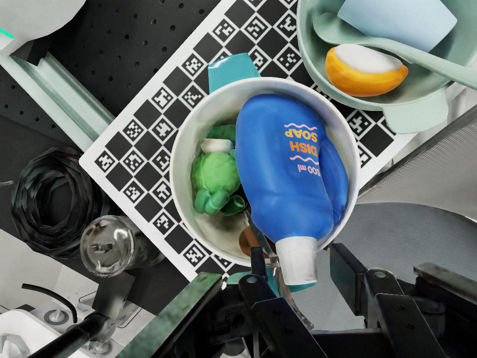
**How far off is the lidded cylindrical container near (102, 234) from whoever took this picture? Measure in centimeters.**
24.9cm

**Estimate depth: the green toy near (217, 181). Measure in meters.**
0.208m

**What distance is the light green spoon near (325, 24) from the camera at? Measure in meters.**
0.222m

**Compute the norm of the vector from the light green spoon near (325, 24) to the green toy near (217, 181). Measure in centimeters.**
15.2cm

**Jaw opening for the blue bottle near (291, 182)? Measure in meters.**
0.072m

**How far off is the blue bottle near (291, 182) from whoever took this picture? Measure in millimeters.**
165mm

